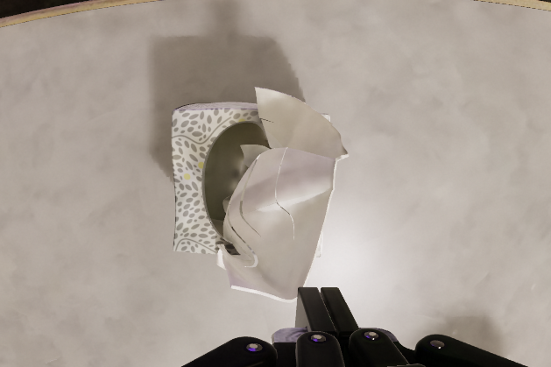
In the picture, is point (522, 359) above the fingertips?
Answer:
no
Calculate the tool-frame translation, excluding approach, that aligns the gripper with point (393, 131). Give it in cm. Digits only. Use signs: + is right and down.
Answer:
(+13, -5)
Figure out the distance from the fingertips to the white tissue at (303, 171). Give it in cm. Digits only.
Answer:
9
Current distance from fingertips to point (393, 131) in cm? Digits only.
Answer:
32
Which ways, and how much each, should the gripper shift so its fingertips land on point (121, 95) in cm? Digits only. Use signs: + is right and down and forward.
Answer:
(-15, -9, +30)
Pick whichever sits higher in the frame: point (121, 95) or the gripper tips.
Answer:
point (121, 95)
